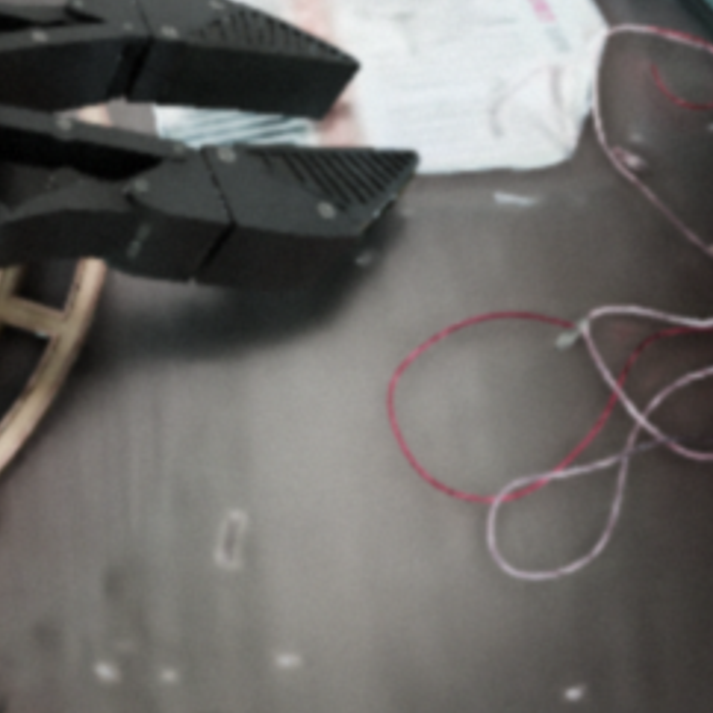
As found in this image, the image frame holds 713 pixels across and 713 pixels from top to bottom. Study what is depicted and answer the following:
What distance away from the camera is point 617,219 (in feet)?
0.732

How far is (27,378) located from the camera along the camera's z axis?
0.208 m

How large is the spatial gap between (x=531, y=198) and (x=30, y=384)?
17.8 cm

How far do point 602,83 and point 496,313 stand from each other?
110mm

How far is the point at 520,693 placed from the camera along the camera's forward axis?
7.16 inches

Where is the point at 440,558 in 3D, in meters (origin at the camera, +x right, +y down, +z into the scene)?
(0.026, 0.059, 0.194)

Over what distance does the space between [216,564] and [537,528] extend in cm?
9.6

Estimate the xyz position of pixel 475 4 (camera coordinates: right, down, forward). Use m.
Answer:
(0.053, -0.139, 0.246)

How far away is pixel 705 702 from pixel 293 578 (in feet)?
0.457

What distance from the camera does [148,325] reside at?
0.213 metres

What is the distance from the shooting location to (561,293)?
21.6 centimetres

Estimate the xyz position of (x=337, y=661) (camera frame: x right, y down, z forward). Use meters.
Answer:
(-0.003, 0.089, 0.185)

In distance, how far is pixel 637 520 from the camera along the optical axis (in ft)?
0.642

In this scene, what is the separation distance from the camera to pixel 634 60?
24.3 cm

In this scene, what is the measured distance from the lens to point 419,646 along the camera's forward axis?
186mm

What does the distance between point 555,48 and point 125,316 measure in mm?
192

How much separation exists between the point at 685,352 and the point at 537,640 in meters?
0.103

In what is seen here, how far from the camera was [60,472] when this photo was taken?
200mm
